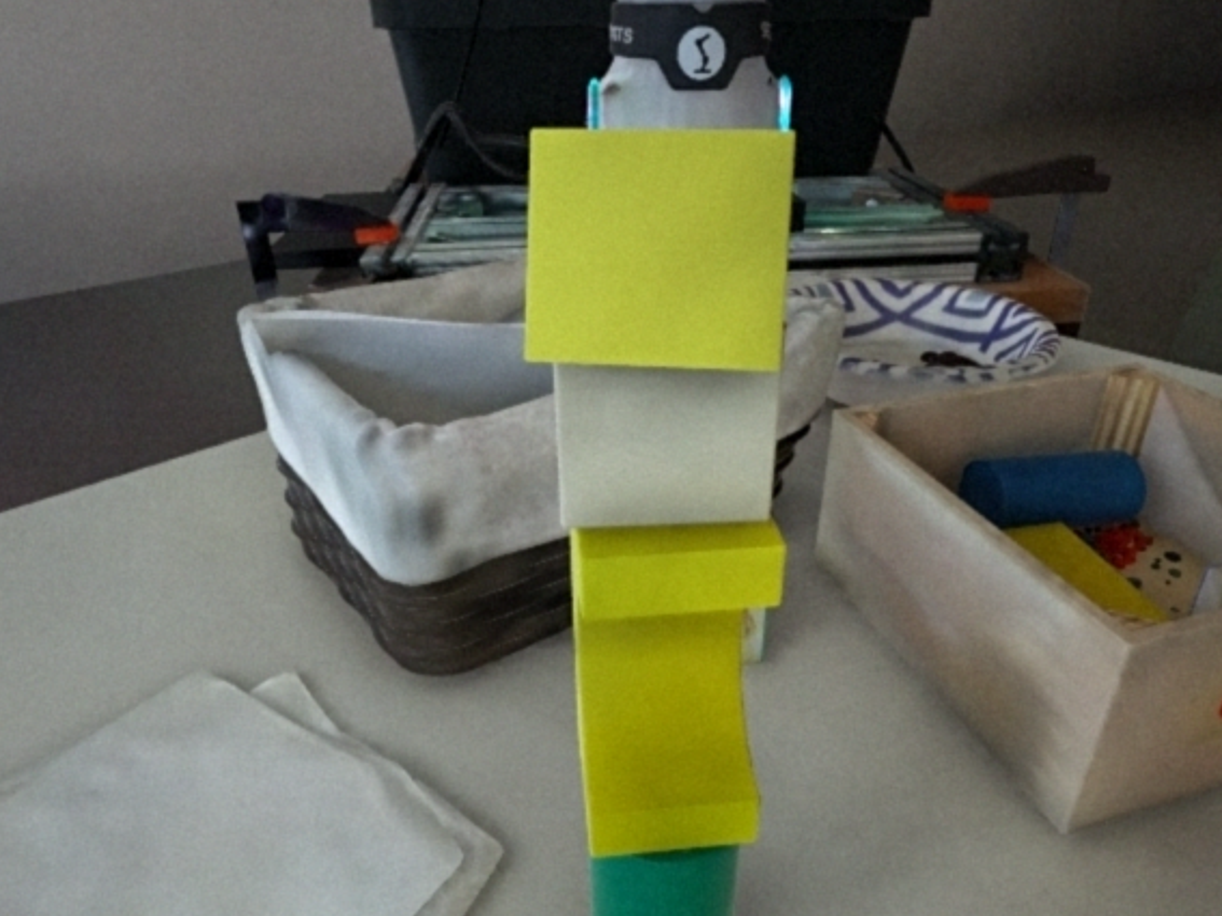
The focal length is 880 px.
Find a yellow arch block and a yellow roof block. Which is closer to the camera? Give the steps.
Yellow arch block: at (649, 669), depth ≈ 15.3 cm
Yellow roof block: at (639, 240), depth ≈ 9.7 cm
Compare the depths: 9.7 < 15.3
Closer: yellow roof block
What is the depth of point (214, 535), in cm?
35.1
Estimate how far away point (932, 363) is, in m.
0.483
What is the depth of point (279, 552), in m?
0.340
